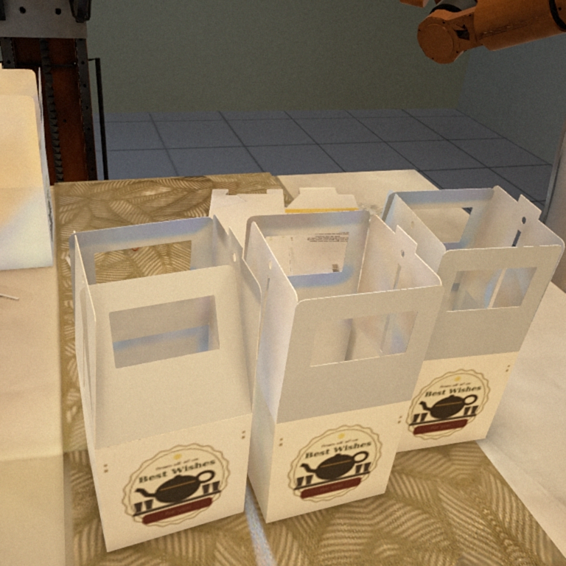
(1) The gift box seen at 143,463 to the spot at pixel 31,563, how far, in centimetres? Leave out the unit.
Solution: 11.5
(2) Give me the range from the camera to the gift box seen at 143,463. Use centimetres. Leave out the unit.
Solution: 38.6
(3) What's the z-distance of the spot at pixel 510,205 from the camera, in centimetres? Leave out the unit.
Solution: 49.4
